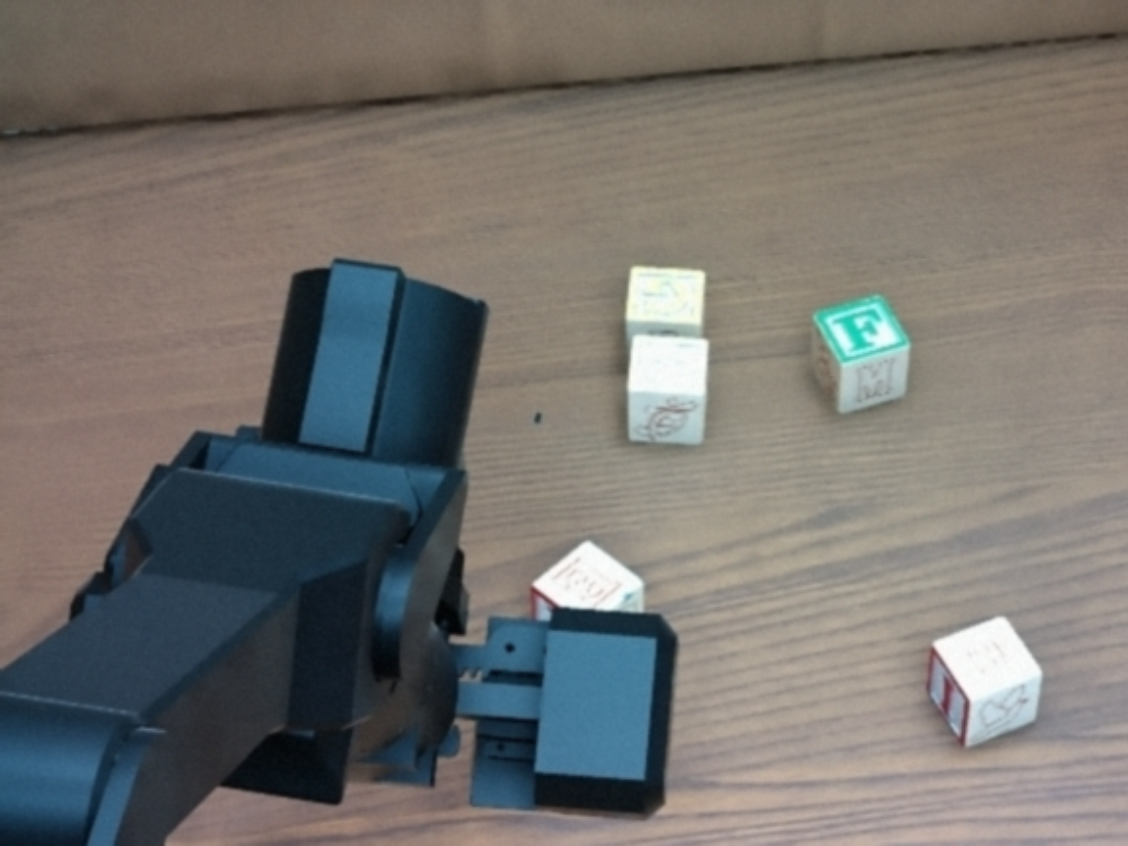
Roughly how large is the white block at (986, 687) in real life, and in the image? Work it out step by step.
Physical size ≈ 4.0 cm
Edges: (964, 630), (1004, 732)
Apparent size = √((1004 - 964)² + (732 - 630)²) = 110 px
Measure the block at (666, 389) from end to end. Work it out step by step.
Physical size ≈ 4.2 cm
Edges: (664, 442), (670, 336)
Apparent size = √((670 - 664)² + (442 - 336)²) = 106 px
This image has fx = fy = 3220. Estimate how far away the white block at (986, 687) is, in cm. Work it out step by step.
Distance from the camera = focal length × physical size / apparent size = 3220 × 4.0 / 110 = 117.1 cm
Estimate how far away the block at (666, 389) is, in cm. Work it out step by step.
Distance from the camera = focal length × physical size / apparent size = 3220 × 4.2 / 106 = 127.6 cm
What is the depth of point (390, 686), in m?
0.84
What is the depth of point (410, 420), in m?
0.89
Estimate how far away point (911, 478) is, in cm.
126.6
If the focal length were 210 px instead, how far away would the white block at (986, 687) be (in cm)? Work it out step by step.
Distance from the camera = focal length × physical size / apparent size = 210 × 4.0 / 110 = 7.6 cm
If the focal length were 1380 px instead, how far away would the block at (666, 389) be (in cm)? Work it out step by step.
Distance from the camera = focal length × physical size / apparent size = 1380 × 4.2 / 106 = 54.7 cm
